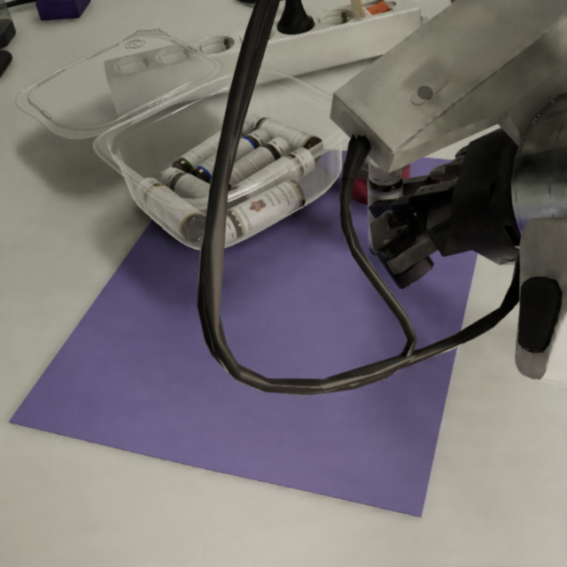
viewer distance to the black plug near (292, 15): 71.8 centimeters
larger camera distance pixel (391, 296) or pixel (277, 422): pixel (277, 422)
far object pixel (384, 314) vs pixel (500, 89): pixel (384, 314)
pixel (22, 83) observed depth: 80.7 centimeters
depth order pixel (19, 459) vs pixel (26, 25) - farther: pixel (26, 25)
pixel (19, 459) / the black plug near (292, 15) distance: 49.6 centimeters
